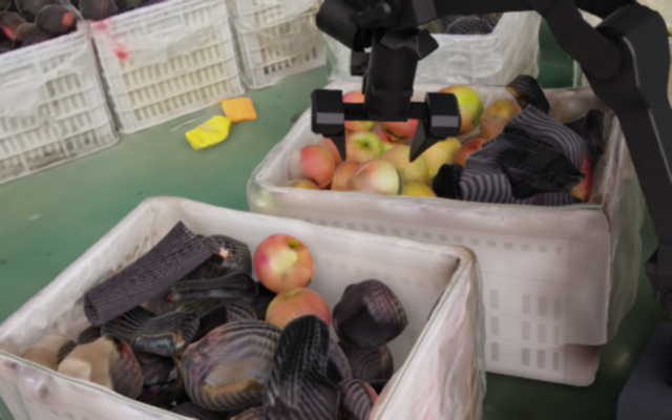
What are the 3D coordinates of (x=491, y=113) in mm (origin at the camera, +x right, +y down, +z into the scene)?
(241, -148, 1273)

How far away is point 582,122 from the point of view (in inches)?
48.14

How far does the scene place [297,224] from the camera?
1.068 m

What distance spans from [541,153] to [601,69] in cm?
37.4

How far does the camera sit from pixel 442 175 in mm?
1133

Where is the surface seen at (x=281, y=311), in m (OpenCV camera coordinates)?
(-0.064, 0.119, 0.970)

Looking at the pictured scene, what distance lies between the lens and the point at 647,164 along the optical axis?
788mm

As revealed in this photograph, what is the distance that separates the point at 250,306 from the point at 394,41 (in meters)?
0.374

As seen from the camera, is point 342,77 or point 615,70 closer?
point 615,70

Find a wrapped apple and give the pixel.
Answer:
[206, 369]

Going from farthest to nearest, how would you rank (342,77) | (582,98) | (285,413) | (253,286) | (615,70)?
1. (342,77)
2. (582,98)
3. (253,286)
4. (285,413)
5. (615,70)

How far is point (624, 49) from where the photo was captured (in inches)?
28.67

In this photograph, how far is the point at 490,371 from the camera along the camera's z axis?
1189mm

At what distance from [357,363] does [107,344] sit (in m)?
0.303

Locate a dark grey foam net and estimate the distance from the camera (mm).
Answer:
(108, 301), 977 mm

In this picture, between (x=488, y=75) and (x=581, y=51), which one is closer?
(x=581, y=51)

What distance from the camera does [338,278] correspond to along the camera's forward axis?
1074mm

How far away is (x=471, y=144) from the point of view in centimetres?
117.2

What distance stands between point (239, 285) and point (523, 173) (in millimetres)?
398
